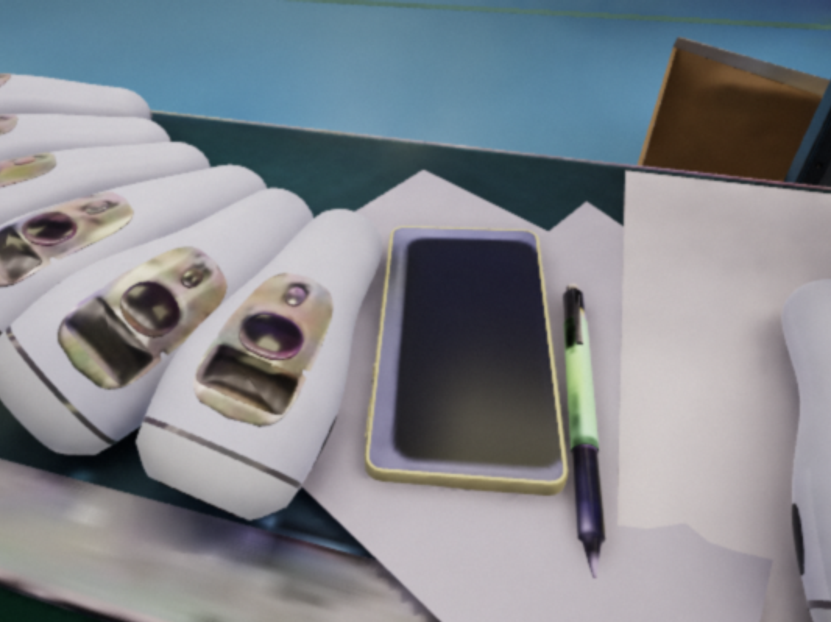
**Question:** Looking at the picture, what's the actual width of the black phone in cm? Tell me briefly.
**Answer:** Width-wise, the black phone comes in at 8.1 centimetres.

**Question:** Kindly provide the distance between the pen at (583,482) and the black phone at (495,402). Report lengths in cm. Tell me briefly.
**Answer:** distance from the pen at (583,482) to the black phone at (495,402) is roughly 4.9 centimetres

